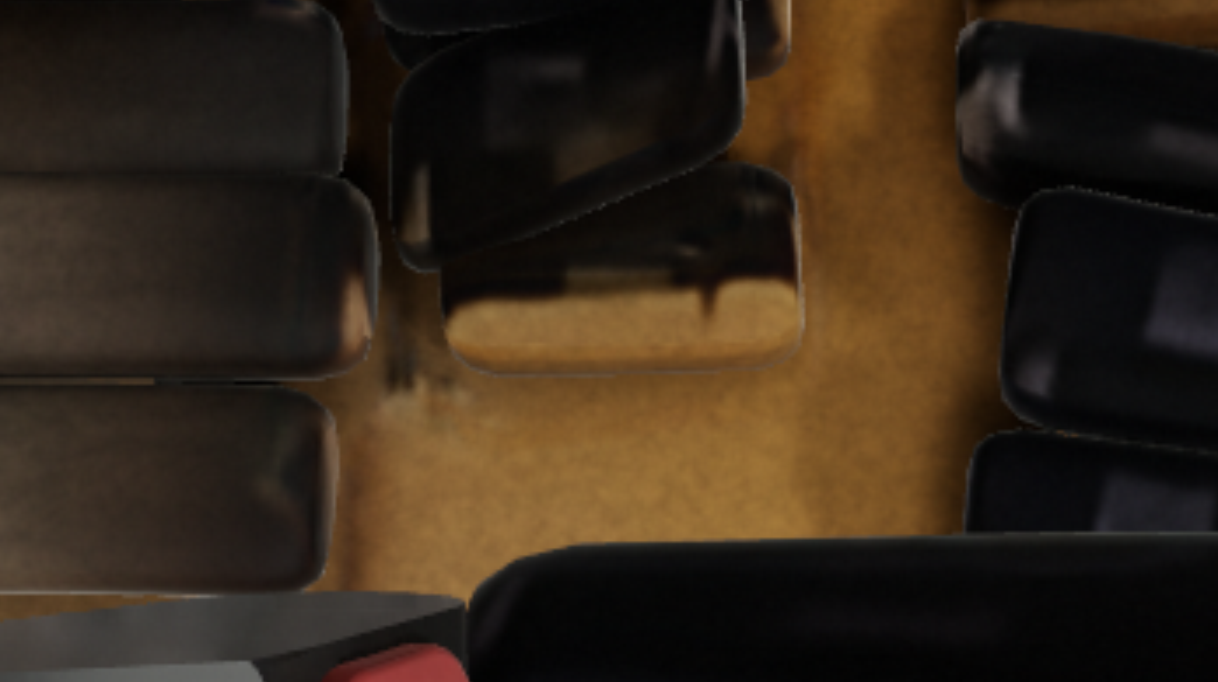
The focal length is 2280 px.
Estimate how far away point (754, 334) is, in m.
0.414
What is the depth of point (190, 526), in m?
0.394
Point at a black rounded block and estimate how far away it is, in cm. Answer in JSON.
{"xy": [631, 96], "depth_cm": 40.0}
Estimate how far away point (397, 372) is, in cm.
42.6
